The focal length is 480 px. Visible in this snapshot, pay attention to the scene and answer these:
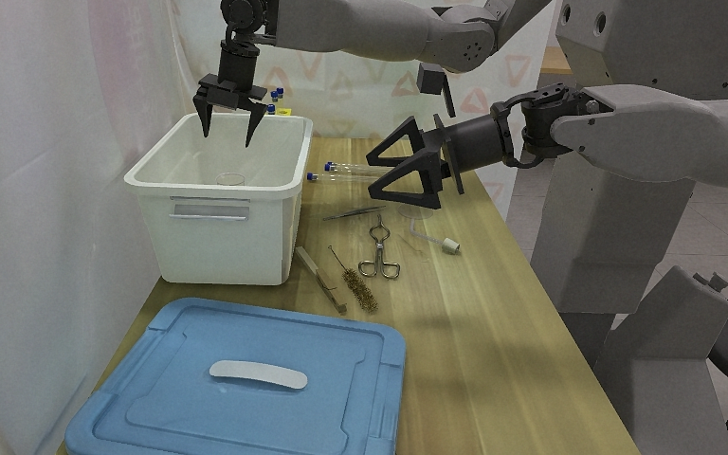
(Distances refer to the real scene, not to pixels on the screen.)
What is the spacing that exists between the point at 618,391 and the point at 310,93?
1013 millimetres

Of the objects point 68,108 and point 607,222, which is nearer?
point 68,108

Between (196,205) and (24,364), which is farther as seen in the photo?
(196,205)

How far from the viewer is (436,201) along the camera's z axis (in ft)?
1.715

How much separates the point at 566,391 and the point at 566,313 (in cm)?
38.0

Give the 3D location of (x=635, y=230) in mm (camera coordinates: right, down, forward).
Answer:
(455, 6, 806)

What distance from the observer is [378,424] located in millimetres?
514

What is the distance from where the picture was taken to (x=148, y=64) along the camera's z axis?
0.762 m

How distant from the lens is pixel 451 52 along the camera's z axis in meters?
0.915

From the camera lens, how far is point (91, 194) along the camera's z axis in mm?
606

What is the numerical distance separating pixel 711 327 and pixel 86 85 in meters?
1.185

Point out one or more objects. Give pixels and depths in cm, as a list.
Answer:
- test tube brush [354, 278]: 74.5 cm
- blue capped test tube [341, 176]: 107.0 cm
- wooden test tube clamp [327, 283]: 71.6 cm

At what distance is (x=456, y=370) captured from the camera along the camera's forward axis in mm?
604

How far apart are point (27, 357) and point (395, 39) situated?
69.9 centimetres

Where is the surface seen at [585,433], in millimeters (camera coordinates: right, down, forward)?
(245, 228, 532)

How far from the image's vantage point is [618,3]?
2.079 feet

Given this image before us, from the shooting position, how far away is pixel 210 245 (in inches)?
26.84

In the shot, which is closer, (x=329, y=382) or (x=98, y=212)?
(x=329, y=382)
